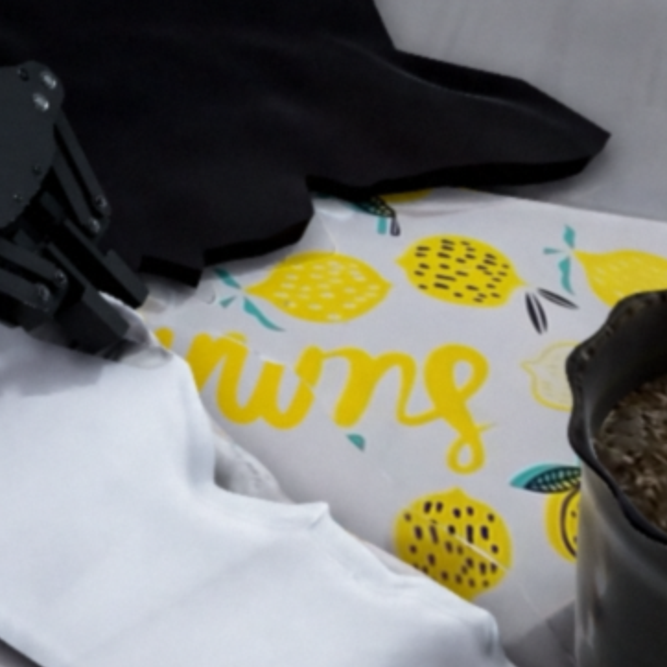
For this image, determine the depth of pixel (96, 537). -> 0.579 metres.
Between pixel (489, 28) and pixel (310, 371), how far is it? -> 0.224 metres.
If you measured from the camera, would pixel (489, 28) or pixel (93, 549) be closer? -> Pixel (93, 549).
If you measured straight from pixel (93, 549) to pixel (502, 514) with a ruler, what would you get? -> 0.132 metres.
